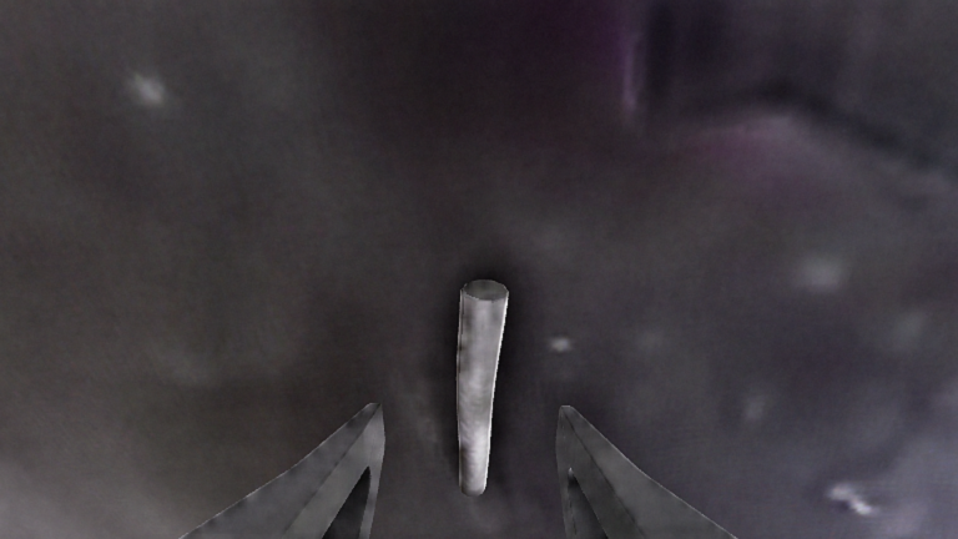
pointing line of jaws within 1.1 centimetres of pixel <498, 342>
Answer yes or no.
No

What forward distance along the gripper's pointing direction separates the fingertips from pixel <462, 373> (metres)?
~0.007 metres

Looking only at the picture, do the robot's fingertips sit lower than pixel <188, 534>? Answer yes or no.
No

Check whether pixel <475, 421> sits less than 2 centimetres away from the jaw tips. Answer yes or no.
Yes

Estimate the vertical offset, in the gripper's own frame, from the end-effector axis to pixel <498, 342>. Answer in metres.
Up by 0.020 metres

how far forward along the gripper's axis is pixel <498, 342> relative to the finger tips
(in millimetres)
~7 millimetres

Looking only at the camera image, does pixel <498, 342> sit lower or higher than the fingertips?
Higher

